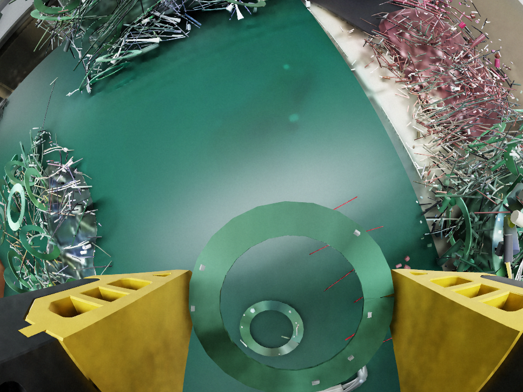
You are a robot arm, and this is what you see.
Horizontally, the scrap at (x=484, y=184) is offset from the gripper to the right.
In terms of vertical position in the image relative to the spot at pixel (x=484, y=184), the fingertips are further down.
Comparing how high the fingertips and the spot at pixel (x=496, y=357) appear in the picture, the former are higher.
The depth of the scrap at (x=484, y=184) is 0.21 meters.
